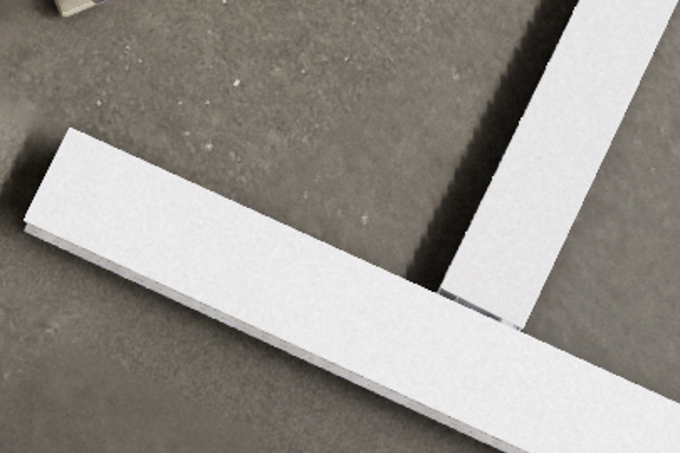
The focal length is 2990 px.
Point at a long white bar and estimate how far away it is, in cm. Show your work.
Location: (570, 432)
Endpoints: (341, 377), (388, 272)
Apparent span = sqrt((388 - 341)^2 + (377 - 272)^2) = 115 px
Real span ≈ 9.1 cm
Depth = focal length * real span / apparent span = 2990 * 9.1 / 115 = 236.6 cm
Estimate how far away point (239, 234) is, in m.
2.37
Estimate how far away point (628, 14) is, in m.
2.45
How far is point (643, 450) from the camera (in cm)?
232.2
